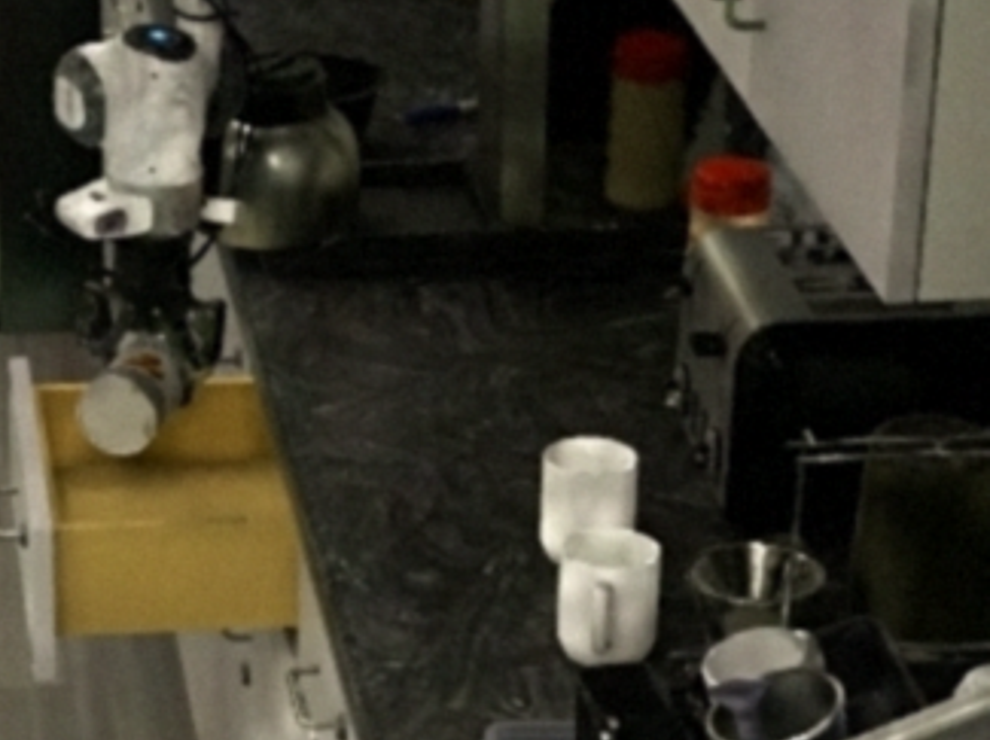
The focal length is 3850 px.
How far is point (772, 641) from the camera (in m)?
2.643
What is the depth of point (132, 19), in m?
5.142
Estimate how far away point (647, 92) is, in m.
3.738
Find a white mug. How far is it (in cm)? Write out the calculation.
Pixel: (604, 574)
Opposite edges: (558, 594), (657, 600)
Apparent span = sqrt((657 - 558)**2 + (600 - 594)**2) = 99 px
Physical span ~ 7.7 cm
Depth = focal length * physical span / apparent span = 3850 * 7.7 / 99 = 299.4 cm
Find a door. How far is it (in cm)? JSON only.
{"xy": [857, 111], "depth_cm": 255.3}
